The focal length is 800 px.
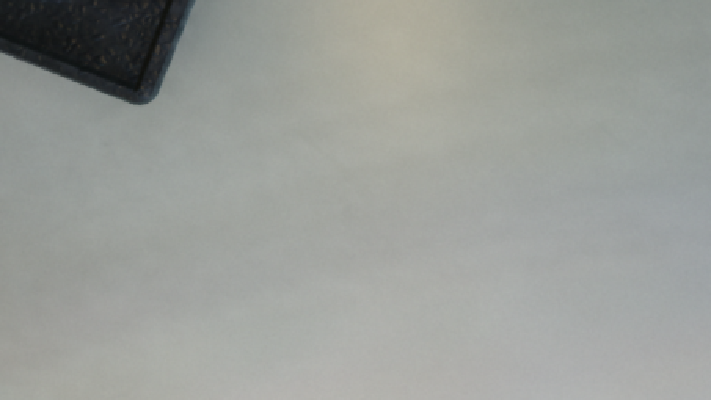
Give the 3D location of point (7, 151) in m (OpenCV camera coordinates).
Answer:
(-0.105, -0.015, 0.241)

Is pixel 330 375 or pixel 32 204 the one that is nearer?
pixel 32 204

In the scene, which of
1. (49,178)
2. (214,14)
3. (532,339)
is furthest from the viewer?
(532,339)

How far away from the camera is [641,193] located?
255 millimetres

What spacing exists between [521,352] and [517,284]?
3.6 centimetres

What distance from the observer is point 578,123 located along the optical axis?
23.9 centimetres

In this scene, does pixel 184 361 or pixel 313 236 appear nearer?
pixel 313 236

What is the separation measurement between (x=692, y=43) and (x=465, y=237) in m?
0.091

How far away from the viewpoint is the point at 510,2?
0.215 metres

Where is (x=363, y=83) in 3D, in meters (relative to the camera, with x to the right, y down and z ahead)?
(0.002, -0.033, 0.229)

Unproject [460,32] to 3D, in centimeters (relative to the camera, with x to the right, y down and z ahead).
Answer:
(2.9, -4.6, 22.0)

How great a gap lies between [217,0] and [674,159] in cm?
14.6

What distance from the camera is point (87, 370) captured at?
0.990 feet

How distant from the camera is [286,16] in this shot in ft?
0.709

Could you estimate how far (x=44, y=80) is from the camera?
0.226 m

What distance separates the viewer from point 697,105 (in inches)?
9.29

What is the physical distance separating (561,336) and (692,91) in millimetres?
106

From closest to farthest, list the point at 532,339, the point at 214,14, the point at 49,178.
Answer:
1. the point at 214,14
2. the point at 49,178
3. the point at 532,339

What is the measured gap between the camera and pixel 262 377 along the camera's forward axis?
0.306 metres

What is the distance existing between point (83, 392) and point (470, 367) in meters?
0.150

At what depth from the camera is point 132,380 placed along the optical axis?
0.306 m

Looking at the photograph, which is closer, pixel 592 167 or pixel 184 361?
pixel 592 167
